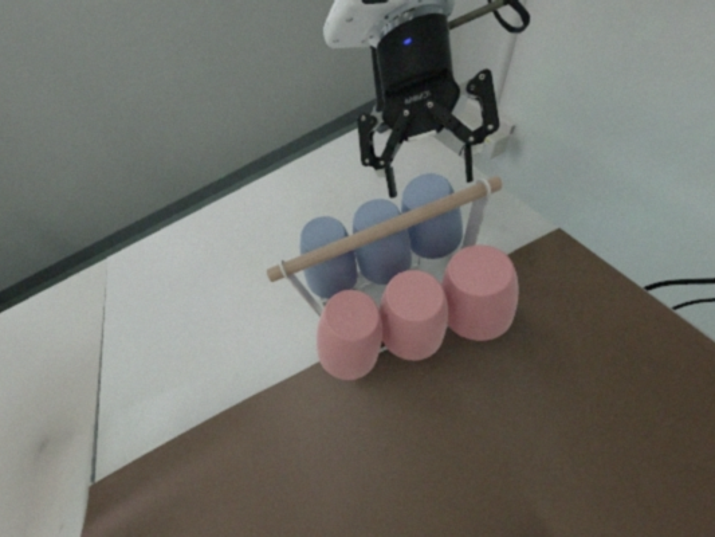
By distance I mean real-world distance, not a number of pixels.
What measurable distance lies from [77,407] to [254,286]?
1.179 ft

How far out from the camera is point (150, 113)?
1.376 metres

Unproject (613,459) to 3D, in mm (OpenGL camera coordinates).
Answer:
(257, -195, -294)

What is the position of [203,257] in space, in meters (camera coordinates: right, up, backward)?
(-0.338, 0.024, -0.538)

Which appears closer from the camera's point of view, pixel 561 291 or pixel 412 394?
pixel 412 394

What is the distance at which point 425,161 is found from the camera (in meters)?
0.566

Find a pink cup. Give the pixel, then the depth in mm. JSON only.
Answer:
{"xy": [349, 344], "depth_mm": 239}

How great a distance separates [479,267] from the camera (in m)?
0.251

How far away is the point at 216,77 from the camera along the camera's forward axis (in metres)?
1.412

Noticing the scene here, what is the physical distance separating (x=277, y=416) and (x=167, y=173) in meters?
1.912

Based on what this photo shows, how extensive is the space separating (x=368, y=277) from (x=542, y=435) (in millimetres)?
263

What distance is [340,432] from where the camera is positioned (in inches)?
13.29

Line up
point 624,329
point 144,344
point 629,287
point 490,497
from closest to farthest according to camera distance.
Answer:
1. point 490,497
2. point 624,329
3. point 629,287
4. point 144,344

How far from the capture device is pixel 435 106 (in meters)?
0.290

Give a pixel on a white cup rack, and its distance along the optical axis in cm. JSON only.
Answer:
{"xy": [483, 195], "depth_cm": 27.2}

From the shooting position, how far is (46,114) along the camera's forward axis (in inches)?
46.23

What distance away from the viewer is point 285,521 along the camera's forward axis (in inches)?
11.80

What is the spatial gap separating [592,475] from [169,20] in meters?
2.002

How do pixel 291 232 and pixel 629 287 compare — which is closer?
pixel 629 287
